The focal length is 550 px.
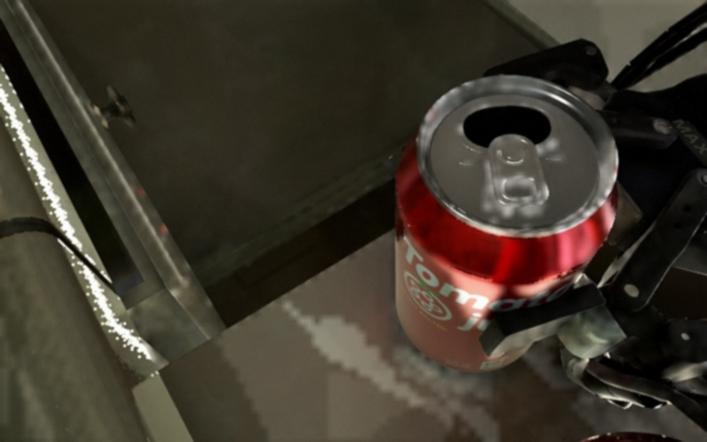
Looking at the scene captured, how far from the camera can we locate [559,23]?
484 mm

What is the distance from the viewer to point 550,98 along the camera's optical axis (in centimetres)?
16.4

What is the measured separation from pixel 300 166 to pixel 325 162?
0.064 m

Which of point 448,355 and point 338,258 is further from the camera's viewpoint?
point 338,258

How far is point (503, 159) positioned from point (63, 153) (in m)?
0.280

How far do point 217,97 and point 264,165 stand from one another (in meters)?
0.206

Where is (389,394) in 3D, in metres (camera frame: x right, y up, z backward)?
(0.016, -0.075, -0.236)

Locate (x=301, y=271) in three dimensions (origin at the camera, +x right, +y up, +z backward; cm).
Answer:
(-11.1, -10.7, -116.7)

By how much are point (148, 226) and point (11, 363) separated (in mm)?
129

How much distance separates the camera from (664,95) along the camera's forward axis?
22.6cm

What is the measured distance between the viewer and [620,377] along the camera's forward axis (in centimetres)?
17.2

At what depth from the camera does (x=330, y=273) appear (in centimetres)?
26.5

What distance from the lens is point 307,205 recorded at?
118.3 centimetres

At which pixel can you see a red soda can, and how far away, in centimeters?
[468, 255], 15.0 centimeters

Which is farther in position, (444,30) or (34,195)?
(444,30)

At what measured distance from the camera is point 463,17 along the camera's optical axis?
3.357 ft

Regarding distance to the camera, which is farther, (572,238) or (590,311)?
(590,311)

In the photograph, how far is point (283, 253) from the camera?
1.189 m
